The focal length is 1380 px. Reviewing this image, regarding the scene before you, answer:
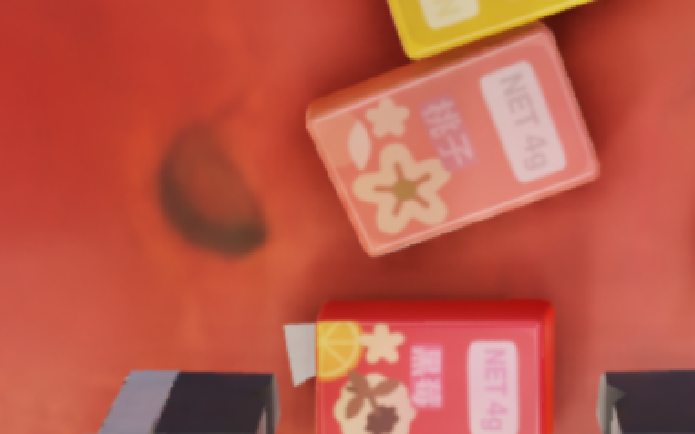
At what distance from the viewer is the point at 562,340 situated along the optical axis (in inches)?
5.96

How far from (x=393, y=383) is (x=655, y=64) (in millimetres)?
43

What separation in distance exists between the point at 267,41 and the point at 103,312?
0.117 ft

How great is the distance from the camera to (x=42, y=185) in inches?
5.89

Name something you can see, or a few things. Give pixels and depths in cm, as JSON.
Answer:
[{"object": "red packet", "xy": [442, 398], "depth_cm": 14.7}, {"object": "pink packet", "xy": [489, 123], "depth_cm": 13.7}]

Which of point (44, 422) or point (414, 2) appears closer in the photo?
point (414, 2)

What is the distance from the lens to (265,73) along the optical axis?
0.474 ft

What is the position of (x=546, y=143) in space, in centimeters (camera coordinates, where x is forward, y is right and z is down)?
(13.7, 2.0, -0.7)

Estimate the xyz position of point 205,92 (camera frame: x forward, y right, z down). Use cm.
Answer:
(14.5, -1.5, -1.3)

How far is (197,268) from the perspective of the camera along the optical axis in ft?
0.497

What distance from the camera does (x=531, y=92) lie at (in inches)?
5.35

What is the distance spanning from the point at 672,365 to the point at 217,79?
0.059 meters

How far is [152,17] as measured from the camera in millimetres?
143

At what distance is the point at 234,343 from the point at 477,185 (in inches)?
1.35

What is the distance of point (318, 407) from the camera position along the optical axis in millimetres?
148

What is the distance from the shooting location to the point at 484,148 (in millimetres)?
138
